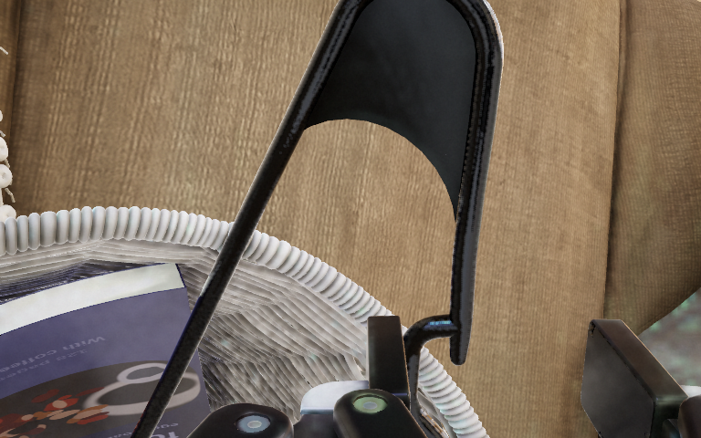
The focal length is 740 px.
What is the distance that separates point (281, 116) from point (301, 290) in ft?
0.895

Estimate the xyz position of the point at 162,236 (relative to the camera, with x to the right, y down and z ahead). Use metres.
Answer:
(-0.056, 0.005, 0.222)

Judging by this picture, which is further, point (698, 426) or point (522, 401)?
point (522, 401)

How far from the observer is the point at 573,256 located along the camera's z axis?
0.656m

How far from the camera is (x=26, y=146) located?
1.492 ft

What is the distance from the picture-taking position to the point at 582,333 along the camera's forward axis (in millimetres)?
665

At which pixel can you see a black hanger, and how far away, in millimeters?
(438, 106), 187 millimeters

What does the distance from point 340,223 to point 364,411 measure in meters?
0.413

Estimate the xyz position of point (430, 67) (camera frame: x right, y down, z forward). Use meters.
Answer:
(0.020, -0.038, 0.183)

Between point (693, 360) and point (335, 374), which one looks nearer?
point (335, 374)

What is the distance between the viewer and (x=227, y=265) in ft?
0.752

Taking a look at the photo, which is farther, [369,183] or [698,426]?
[369,183]

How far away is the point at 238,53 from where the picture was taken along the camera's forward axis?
19.81 inches

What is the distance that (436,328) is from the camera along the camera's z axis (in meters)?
0.211

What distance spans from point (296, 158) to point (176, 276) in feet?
0.877

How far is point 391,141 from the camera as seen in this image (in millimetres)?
554

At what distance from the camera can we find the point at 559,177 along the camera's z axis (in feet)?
2.120

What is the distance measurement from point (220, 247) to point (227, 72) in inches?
11.42
